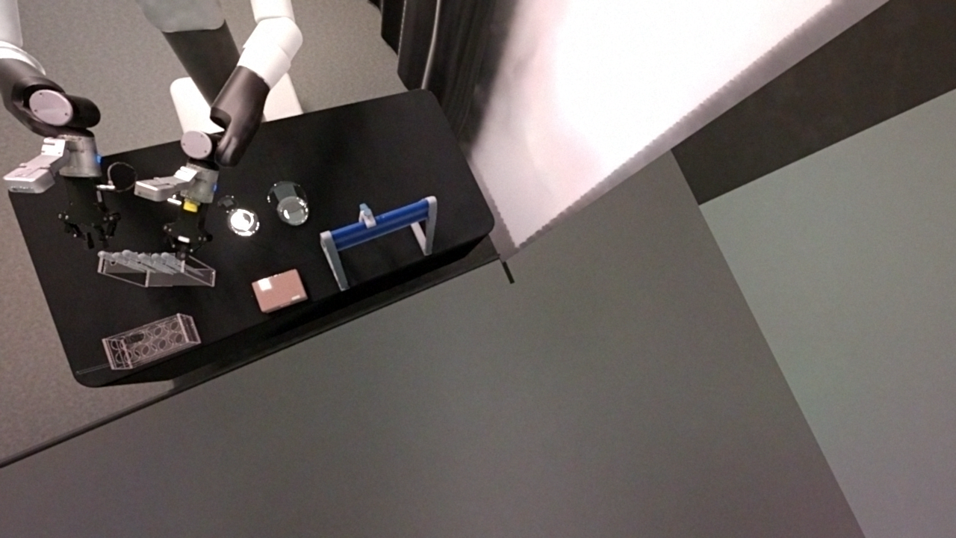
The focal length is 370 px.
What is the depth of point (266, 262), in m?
1.070
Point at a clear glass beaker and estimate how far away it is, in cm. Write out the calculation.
Position in the image: (292, 205)
Endpoints: (279, 182), (300, 224)
Size in pixels = √((300 - 279)² + (224 - 182)²) = 47 px
Physical size ≈ 13.4 cm
Distance = focal length × physical size / size in pixels = 370 × 13.4 / 47 = 105.5 cm
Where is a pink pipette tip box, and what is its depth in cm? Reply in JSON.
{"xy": [269, 294], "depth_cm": 100.4}
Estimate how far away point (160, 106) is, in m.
1.767
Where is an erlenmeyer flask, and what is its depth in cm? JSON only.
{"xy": [247, 223], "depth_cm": 102.2}
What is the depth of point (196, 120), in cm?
154.6
